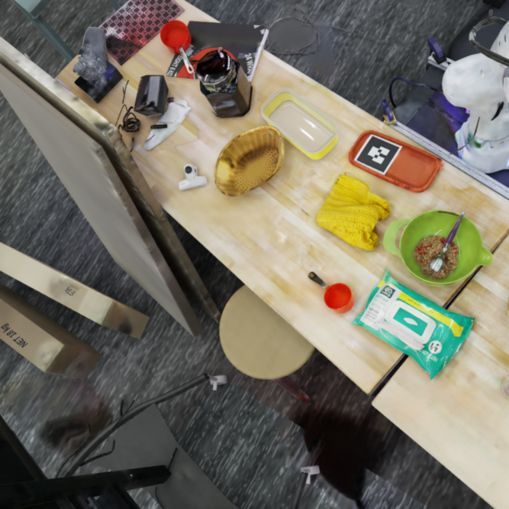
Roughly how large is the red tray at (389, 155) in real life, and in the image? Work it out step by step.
True span ≈ 24.1 cm
Edge pixels: (354, 143), (434, 179)
Span in pixels = √((434 − 354)² + (179 − 143)²) = 88 px
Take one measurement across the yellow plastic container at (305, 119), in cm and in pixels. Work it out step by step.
True span ≈ 11.8 cm
Edge pixels: (287, 139), (313, 105)
Span in pixels = √((313 − 287)² + (139 − 105)²) = 43 px
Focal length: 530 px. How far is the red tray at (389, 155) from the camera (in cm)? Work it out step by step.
Distance from the camera = focal length × true span ÷ span in pixels = 530 × 24.1 ÷ 88 = 145.1 cm
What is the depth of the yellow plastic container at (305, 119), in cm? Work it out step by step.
Distance from the camera = focal length × true span ÷ span in pixels = 530 × 11.8 ÷ 43 = 145.4 cm
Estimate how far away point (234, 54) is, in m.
1.698
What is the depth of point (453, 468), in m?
1.160
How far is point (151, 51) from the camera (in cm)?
180.6
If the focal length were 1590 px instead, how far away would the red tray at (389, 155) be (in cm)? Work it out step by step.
Distance from the camera = focal length × true span ÷ span in pixels = 1590 × 24.1 ÷ 88 = 435.4 cm
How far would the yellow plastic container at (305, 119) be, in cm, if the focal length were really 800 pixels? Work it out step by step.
Distance from the camera = focal length × true span ÷ span in pixels = 800 × 11.8 ÷ 43 = 219.5 cm
